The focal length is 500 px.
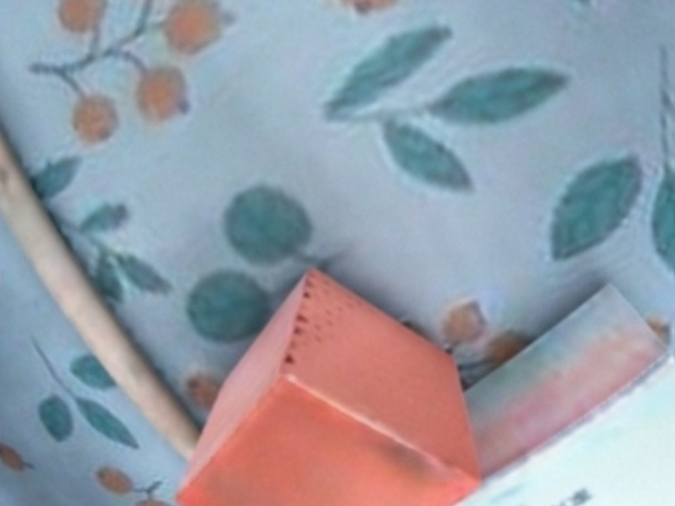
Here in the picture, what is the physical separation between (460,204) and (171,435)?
0.152 m

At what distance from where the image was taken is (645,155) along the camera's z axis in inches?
6.26

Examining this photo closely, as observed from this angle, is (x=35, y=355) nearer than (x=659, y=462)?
No

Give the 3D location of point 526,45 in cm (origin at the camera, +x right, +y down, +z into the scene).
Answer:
(6.3, -6.8, 14.9)

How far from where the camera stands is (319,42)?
0.154m

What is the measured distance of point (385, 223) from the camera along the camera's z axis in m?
0.175

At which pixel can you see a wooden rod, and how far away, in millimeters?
[146, 384], 195 millimeters

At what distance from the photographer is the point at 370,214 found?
0.573 feet

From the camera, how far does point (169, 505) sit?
0.244m

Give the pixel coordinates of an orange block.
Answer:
(335, 420)

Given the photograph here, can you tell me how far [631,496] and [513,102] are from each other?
15.4 centimetres

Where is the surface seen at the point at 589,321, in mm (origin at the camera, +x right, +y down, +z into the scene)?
(94, 26, 172)

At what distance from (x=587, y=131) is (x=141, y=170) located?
16.1cm

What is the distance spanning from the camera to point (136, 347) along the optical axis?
0.204m

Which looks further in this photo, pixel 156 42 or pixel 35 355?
pixel 35 355

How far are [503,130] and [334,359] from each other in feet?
0.306

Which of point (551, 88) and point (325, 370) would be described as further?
point (551, 88)

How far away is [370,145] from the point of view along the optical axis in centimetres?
16.5

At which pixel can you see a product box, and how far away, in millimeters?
(518, 395), 173 millimeters

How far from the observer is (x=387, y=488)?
0.434 ft
